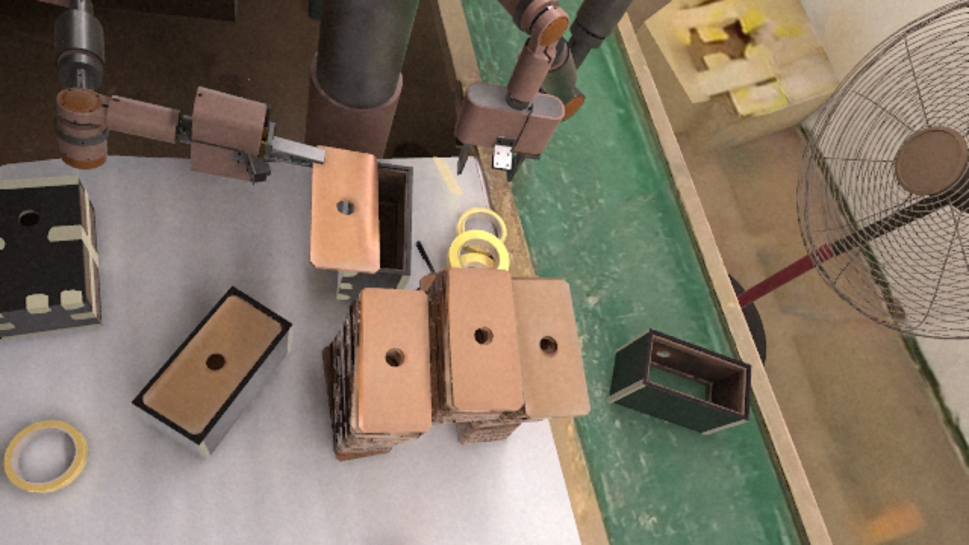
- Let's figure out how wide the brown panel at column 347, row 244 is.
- 0.09 m.
